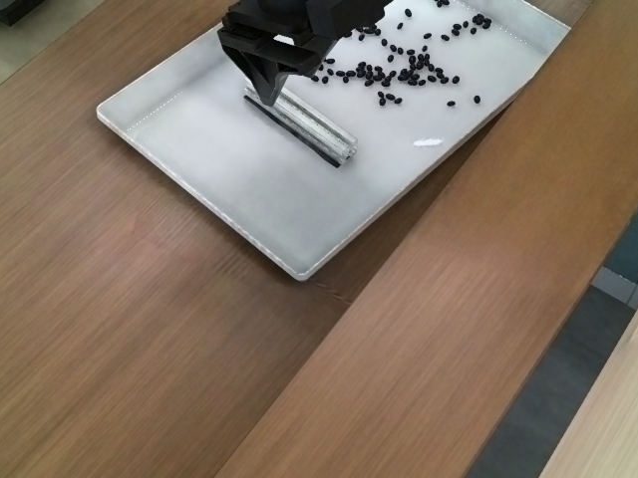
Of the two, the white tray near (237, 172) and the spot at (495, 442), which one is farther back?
the spot at (495, 442)
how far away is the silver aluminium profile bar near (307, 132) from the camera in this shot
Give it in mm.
around 887 millimeters
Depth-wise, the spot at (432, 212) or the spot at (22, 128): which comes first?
the spot at (432, 212)
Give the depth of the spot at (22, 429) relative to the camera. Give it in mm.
around 728 millimeters
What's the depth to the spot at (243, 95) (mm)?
around 925 millimeters
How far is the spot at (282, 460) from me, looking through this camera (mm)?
around 602 millimeters
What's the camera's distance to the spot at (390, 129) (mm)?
around 904 millimeters
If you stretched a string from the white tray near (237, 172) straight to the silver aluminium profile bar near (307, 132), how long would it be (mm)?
around 73 millimeters
